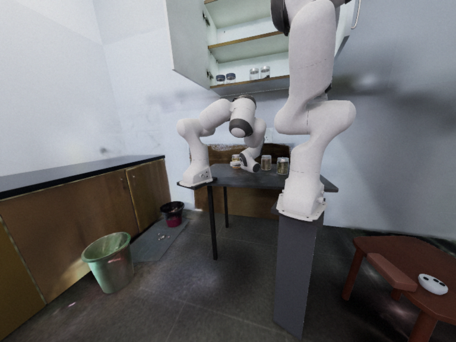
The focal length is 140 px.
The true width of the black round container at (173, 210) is 26.5cm.
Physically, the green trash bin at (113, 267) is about 38.8cm in length.
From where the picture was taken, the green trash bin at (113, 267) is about 91.8cm away.
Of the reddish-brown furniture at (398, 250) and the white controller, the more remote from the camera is the reddish-brown furniture.
